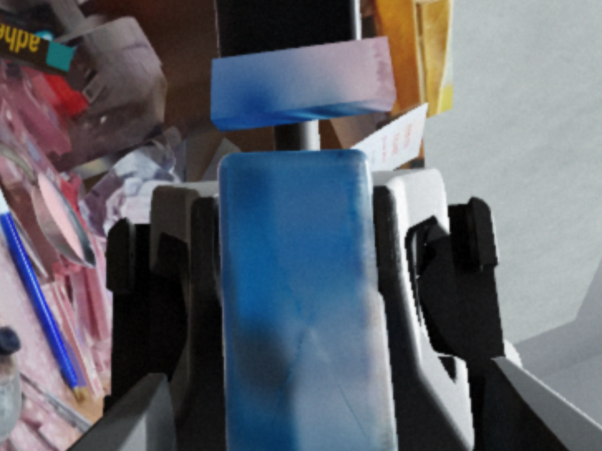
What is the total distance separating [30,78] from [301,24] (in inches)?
14.06

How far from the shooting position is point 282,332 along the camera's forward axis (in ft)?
0.373

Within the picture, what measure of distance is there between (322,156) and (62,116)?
49.8 centimetres

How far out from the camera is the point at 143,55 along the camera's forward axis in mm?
586

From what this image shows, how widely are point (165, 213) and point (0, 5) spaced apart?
0.381 metres

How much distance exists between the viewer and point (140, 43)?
58.0 cm

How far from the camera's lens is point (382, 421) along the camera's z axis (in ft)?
0.376

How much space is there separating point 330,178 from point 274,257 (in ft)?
0.046

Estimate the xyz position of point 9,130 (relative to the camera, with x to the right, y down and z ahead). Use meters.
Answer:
(-0.177, -0.058, 0.479)

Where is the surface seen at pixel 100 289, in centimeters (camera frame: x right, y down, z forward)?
(-14.0, 4.4, 55.3)

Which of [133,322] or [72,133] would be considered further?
[72,133]

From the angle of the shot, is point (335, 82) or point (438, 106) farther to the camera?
point (438, 106)

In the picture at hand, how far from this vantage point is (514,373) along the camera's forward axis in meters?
0.105

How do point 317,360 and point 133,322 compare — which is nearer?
point 317,360

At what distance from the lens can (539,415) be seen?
0.092 meters

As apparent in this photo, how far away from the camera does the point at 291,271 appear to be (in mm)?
114

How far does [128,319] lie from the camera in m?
0.209
